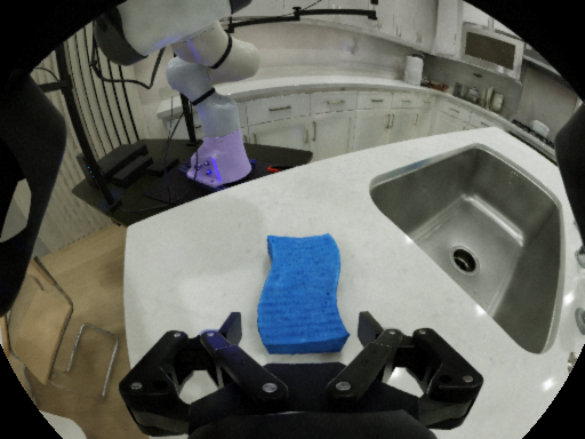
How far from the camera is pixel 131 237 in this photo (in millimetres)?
261

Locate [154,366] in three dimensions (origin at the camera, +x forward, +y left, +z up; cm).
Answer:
(6.4, 5.7, -6.1)

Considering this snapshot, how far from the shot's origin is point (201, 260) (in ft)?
0.767

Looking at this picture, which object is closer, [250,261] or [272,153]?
[250,261]

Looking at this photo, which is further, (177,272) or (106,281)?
(106,281)

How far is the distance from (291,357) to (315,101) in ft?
5.293

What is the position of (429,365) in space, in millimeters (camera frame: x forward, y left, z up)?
(75, -66, -71)

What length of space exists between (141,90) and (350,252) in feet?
6.322

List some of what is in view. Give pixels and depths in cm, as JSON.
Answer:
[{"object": "drawer", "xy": [323, 103], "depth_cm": 147.2}, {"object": "blue sponge", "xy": [310, 292], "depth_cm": 17.6}, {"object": "dining chair", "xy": [64, 313], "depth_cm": 54.1}]

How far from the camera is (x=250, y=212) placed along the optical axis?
11.61 inches

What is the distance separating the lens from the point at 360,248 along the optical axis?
24.3cm

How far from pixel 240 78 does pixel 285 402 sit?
594 mm

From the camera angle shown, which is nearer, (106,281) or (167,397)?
(167,397)

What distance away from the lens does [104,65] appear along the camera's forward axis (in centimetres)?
88.1

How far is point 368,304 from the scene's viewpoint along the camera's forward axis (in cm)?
19.0

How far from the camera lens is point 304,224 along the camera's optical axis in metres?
0.274

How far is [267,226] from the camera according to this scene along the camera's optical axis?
0.273 m

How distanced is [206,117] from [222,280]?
0.460 metres
